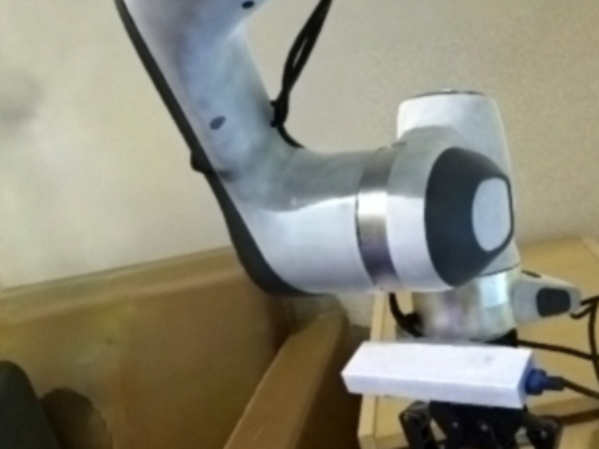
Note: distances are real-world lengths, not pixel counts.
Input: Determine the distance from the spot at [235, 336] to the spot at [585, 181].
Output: around 67.1 cm
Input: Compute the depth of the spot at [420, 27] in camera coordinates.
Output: around 112.5 cm
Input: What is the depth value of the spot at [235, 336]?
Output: around 115.7 cm
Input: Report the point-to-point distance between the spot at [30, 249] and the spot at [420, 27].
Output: around 83.8 cm
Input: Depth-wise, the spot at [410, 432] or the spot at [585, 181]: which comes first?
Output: the spot at [410, 432]
